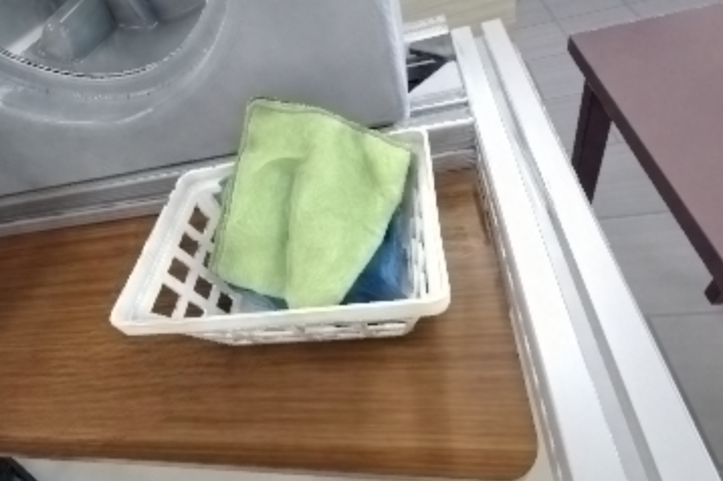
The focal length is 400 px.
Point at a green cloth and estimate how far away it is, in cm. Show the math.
Position in the image: (326, 188)
Edges: (286, 298), (333, 113)
Size in the image = √((333 − 286)² + (298 − 113)²) = 191 px
Actual size ≈ 9.7 cm
Distance from the camera = focal length × actual size ÷ size in the image = 400 × 9.7 ÷ 191 = 20.3 cm
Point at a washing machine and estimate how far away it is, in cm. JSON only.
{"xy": [305, 27], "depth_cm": 21.9}
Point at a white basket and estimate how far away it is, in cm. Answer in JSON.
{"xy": [202, 182], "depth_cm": 24.1}
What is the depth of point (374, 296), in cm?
20.8
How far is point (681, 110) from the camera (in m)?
0.420
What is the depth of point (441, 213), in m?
0.251
